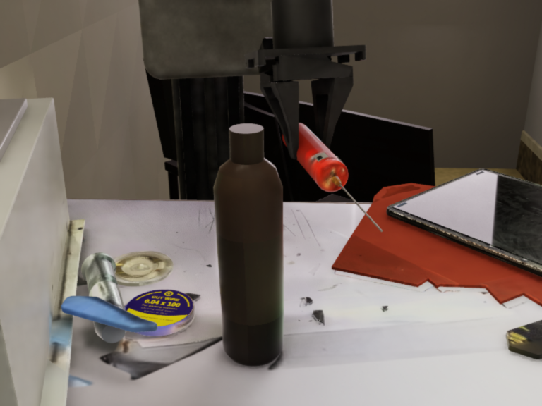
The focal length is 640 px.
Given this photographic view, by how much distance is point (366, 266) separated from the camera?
52.9 cm

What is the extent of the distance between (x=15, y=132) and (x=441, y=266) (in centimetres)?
34.6

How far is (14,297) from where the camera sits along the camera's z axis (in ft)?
1.039

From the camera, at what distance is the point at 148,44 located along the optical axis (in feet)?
2.471

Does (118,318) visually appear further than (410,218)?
No

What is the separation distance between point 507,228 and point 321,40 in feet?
0.781

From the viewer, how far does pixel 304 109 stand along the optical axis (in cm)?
138.9

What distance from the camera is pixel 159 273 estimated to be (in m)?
0.516

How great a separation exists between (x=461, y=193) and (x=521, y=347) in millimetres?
249

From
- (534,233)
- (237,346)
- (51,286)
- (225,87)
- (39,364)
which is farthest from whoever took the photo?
(225,87)

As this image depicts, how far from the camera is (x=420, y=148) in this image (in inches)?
48.16

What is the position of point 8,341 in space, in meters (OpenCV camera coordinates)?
(-0.122, 0.064, 0.296)

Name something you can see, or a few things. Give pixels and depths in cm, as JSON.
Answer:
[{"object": "tablet", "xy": [468, 221], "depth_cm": 58.5}, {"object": "dark bottle", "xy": [248, 287], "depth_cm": 38.8}]

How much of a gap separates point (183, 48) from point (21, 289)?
0.480 meters

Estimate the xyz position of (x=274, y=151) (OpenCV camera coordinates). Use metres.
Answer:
(0.009, -0.121, 1.480)

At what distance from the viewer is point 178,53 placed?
2.485 feet

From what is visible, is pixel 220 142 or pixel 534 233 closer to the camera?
pixel 534 233

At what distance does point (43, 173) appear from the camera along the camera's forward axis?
1.483ft
